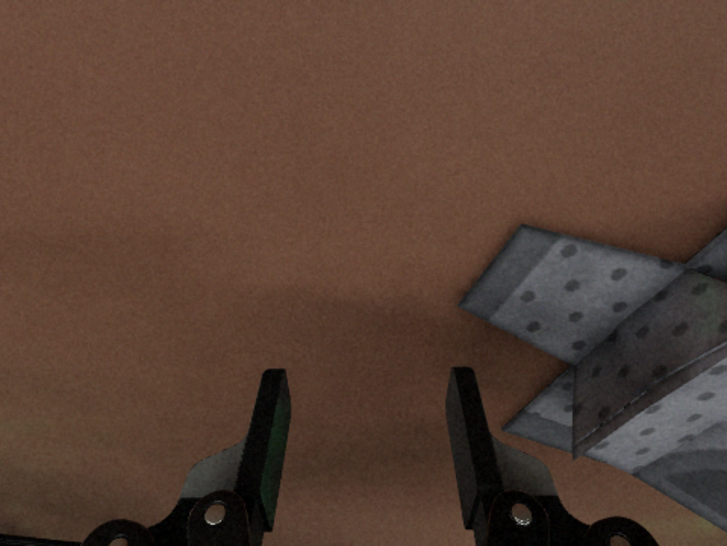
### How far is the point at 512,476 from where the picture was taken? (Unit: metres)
0.105

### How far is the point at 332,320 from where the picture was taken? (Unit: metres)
0.280

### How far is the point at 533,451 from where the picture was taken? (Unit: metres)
0.362

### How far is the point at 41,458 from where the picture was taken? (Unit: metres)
0.373

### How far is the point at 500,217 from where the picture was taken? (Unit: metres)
0.236

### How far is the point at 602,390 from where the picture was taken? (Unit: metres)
0.249

